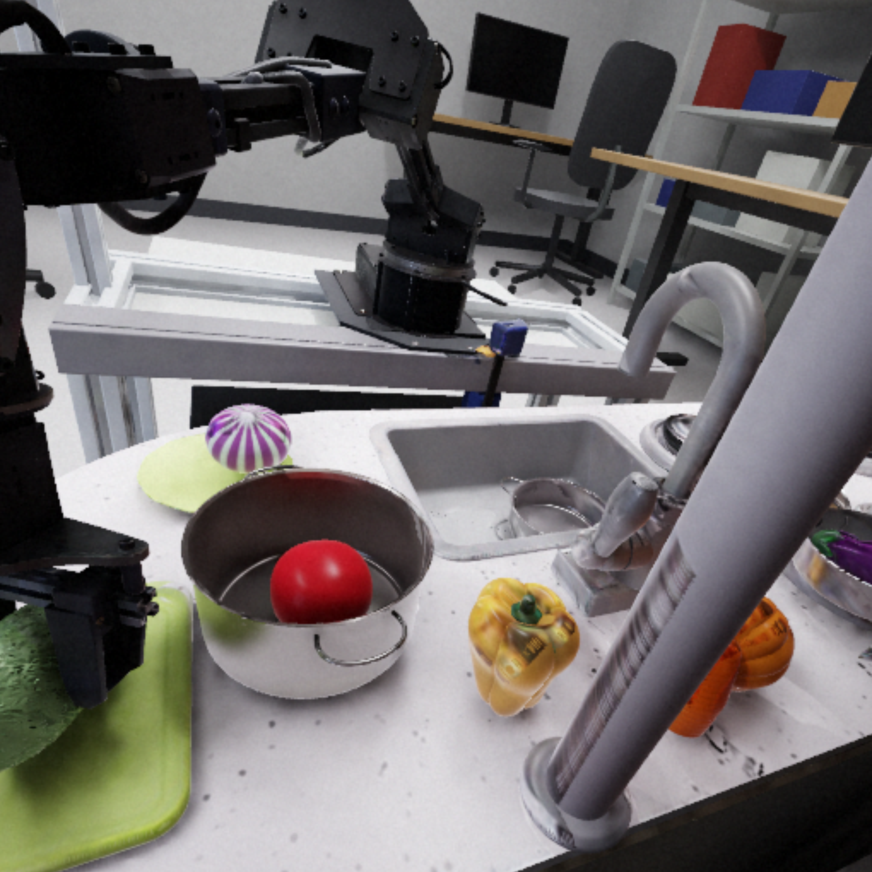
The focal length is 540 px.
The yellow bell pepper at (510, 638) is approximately 4.8 cm in width.
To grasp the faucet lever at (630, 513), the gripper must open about 2.1 cm.
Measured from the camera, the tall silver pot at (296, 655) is 22.5 cm away.
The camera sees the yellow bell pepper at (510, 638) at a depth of 22.3 cm.
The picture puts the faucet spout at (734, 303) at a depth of 26.1 cm.
